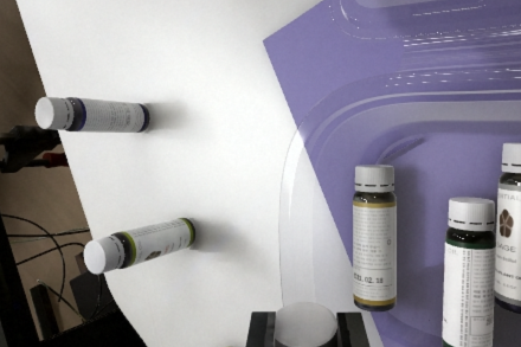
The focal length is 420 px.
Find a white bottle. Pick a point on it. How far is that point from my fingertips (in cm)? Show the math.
Where the fingertips would meet: at (306, 339), depth ≈ 13.2 cm
White bottle: at (120, 111), depth ≈ 30.9 cm
Ahead = object depth - fingertip depth = 30.9 - 13.2 = 17.7 cm
Right of the fingertips ≈ -13.3 cm
Down from the fingertips ≈ -9.2 cm
Straight-line distance = √(ahead² + right² + down²) = √(17.7² + (-13.3)² + (-9.2)²) = 24.0 cm
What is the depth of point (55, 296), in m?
1.658
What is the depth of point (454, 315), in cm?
20.6
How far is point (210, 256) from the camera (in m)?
0.313
